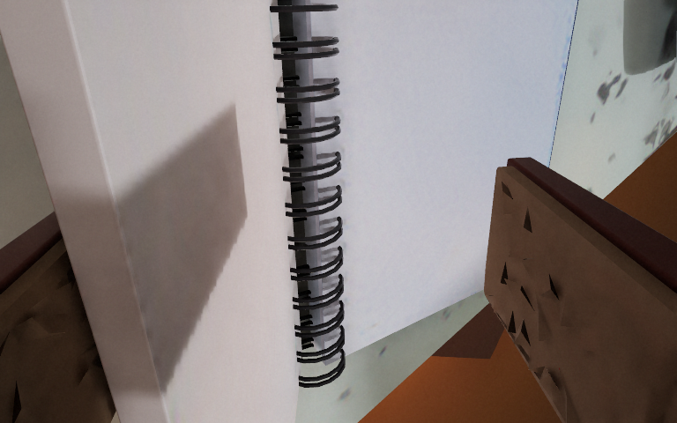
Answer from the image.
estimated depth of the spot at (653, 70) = 31.4 centimeters
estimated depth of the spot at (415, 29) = 16.9 centimeters
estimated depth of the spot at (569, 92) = 26.7 centimeters
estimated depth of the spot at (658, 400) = 3.6 centimeters
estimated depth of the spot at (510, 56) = 20.3 centimeters
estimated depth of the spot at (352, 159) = 17.3 centimeters
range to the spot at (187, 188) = 6.1 centimeters
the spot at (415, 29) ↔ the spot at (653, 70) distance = 23.9 centimeters
